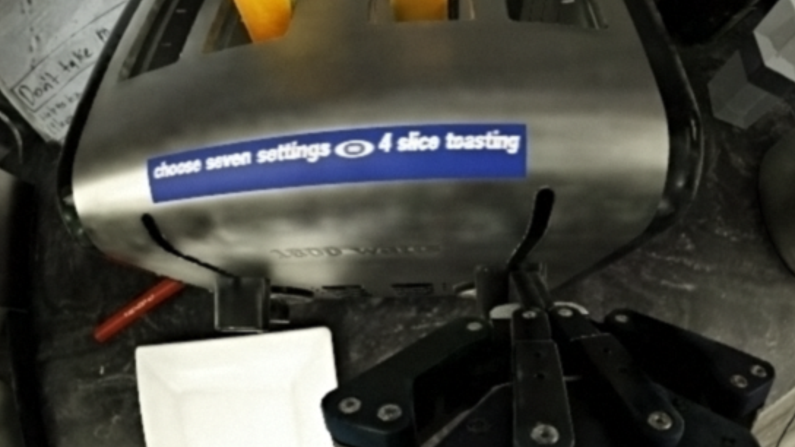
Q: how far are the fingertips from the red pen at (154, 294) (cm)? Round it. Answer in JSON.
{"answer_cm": 30}

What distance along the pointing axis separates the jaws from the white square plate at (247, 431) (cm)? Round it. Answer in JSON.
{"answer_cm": 3}

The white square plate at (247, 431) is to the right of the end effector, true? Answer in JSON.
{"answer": false}

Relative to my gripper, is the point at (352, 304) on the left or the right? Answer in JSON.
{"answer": "left"}

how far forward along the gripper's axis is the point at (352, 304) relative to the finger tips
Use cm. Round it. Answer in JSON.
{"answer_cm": 10}

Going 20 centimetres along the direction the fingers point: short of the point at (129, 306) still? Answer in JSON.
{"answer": false}

